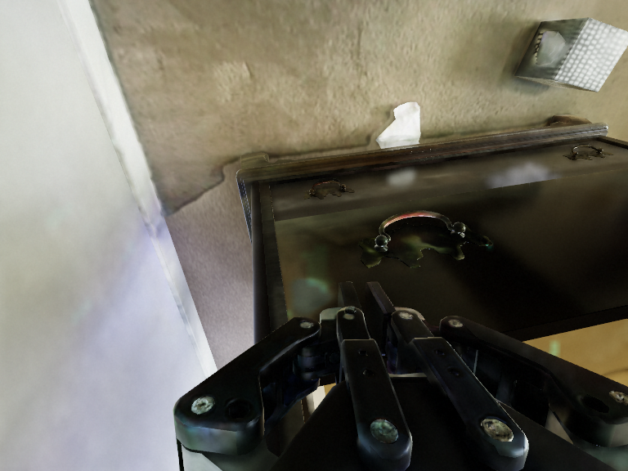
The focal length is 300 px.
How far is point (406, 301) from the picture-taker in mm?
178

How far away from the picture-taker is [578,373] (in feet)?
0.296

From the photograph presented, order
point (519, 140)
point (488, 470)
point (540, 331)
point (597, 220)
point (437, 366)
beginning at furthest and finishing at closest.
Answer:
1. point (519, 140)
2. point (597, 220)
3. point (540, 331)
4. point (437, 366)
5. point (488, 470)

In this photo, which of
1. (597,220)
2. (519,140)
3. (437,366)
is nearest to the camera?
(437,366)

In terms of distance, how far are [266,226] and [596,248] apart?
0.376 m

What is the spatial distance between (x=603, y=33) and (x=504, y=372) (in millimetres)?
852

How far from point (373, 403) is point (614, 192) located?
0.334 m

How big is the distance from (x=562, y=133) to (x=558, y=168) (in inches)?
7.90

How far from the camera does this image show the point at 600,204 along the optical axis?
253 millimetres

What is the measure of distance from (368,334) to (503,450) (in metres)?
0.052

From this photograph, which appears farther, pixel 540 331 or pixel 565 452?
pixel 540 331

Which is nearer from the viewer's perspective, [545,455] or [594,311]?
[545,455]

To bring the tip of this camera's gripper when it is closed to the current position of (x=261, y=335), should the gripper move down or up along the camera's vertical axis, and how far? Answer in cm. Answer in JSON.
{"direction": "down", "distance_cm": 6.5}

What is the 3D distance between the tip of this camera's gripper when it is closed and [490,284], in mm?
87

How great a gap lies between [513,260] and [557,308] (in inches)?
1.70

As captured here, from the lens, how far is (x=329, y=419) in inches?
2.98

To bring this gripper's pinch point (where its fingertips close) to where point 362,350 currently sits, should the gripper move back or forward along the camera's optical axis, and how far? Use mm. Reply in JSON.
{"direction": "back", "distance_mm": 75}

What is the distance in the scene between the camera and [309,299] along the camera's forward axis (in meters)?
0.184

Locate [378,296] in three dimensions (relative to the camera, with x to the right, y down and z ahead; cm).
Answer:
(3.2, 3.0, 14.6)

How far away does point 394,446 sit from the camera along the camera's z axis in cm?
6.2

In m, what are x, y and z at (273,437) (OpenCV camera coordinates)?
(-0.030, 0.149, 0.218)

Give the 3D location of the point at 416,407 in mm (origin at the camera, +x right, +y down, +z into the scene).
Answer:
(27, 46, 79)

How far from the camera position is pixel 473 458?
2.58 inches

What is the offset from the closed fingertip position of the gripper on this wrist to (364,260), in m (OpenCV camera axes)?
(0.011, -0.018, 0.042)

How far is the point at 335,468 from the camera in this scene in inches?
2.50

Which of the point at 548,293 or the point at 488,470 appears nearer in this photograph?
the point at 488,470

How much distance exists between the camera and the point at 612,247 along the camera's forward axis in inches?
8.11
